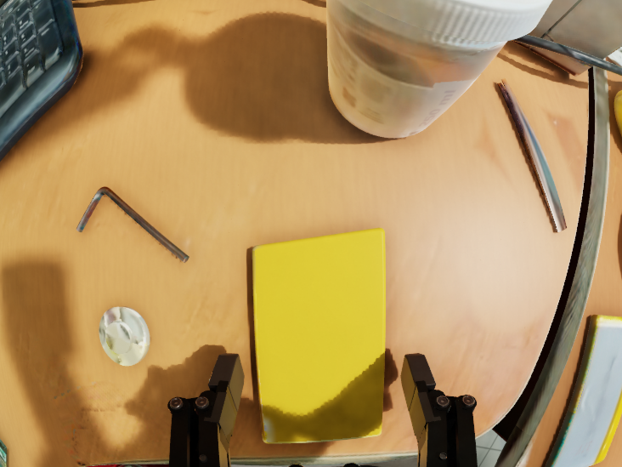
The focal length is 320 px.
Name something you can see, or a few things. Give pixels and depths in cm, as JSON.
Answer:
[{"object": "hex key", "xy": [87, 214], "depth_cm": 14.6}, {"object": "rectangular slab", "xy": [591, 385], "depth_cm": 11.4}, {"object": "tweezers", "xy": [540, 173], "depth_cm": 14.3}, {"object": "small silvery disc", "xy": [117, 321], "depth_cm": 13.7}]

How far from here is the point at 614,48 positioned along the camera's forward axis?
10.5 centimetres

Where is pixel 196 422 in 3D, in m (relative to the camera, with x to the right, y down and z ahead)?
(-0.042, 0.069, 0.098)

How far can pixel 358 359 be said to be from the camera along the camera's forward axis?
13.3 centimetres

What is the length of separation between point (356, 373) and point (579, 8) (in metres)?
0.225

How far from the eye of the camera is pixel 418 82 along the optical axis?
9.1cm

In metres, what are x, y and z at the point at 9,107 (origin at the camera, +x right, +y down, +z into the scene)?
(-0.216, -0.090, 0.143)

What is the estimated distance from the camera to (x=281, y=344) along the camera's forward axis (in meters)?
0.135

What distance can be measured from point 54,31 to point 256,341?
248mm

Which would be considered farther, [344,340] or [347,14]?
[344,340]

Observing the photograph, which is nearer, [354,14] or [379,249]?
[354,14]

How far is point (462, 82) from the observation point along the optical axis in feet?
0.298

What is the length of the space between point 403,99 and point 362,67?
0.019 meters

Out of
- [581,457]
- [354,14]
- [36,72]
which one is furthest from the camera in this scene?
[36,72]

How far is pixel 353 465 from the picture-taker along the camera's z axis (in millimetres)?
73

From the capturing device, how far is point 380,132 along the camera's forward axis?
14.1 cm

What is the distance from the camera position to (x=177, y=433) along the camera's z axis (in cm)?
8.5

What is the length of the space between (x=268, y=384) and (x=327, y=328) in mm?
38
